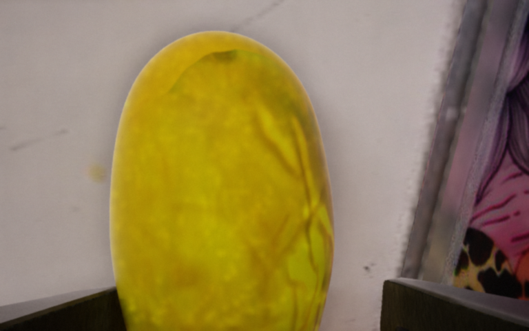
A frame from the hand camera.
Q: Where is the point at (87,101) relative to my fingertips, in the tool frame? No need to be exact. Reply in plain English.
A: You'd move 0.04 m left, 0.04 m up and 0.01 m forward.
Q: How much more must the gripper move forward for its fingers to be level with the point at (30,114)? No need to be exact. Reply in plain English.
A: Close to 0.01 m.
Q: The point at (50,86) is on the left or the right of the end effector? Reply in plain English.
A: Left.
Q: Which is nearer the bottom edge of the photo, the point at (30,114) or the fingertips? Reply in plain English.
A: The fingertips are closer to the bottom edge than the point at (30,114).
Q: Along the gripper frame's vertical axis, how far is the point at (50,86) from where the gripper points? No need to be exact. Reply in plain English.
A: Around 0.05 m up, I think.
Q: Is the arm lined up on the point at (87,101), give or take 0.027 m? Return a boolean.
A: false
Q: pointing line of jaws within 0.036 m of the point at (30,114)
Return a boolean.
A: false
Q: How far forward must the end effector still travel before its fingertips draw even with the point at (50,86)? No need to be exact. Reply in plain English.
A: About 0.01 m along the axis.
